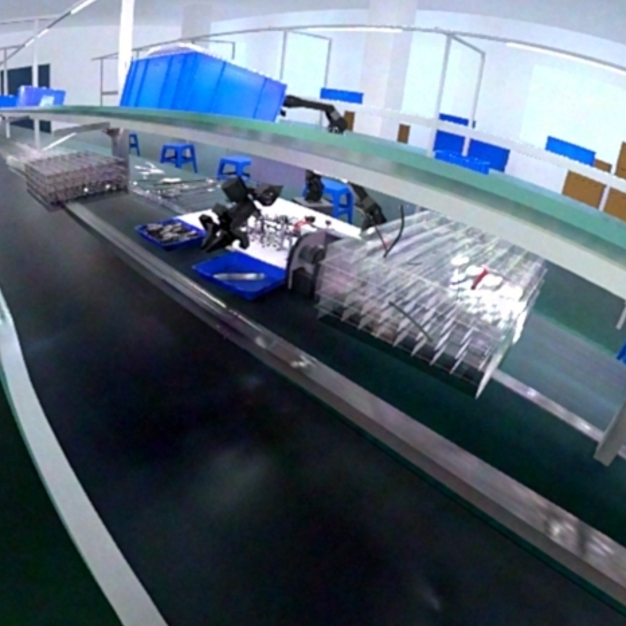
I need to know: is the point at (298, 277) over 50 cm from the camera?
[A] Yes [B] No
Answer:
A
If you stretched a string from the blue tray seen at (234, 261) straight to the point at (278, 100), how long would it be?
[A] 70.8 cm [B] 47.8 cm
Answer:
B
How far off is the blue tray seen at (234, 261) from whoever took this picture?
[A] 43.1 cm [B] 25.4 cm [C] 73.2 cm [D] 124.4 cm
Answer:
D
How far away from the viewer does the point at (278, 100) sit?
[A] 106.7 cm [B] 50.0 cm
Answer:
A
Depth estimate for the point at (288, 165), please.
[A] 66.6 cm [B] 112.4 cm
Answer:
B
